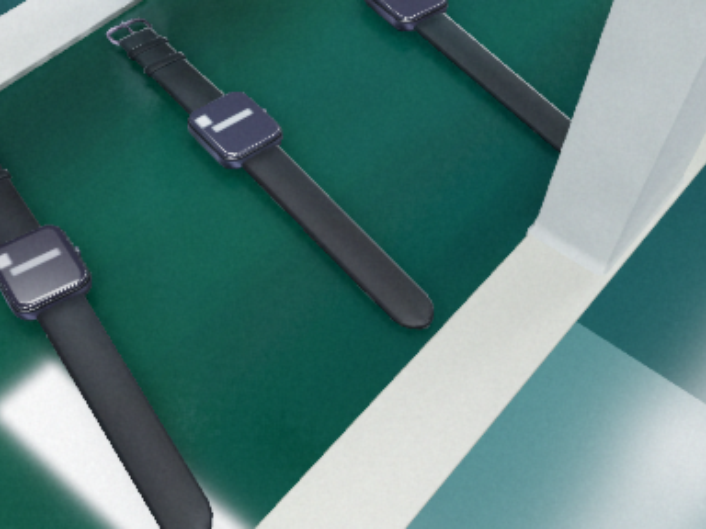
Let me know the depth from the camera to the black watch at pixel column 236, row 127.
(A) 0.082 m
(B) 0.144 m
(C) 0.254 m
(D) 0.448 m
(D) 0.448 m
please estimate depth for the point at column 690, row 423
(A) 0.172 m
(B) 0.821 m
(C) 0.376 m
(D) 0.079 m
(C) 0.376 m
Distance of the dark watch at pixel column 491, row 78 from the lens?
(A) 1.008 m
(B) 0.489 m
(B) 0.489 m
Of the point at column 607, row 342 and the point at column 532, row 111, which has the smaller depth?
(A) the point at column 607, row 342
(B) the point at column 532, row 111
(A) the point at column 607, row 342
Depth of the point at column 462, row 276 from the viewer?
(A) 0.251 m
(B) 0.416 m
(B) 0.416 m
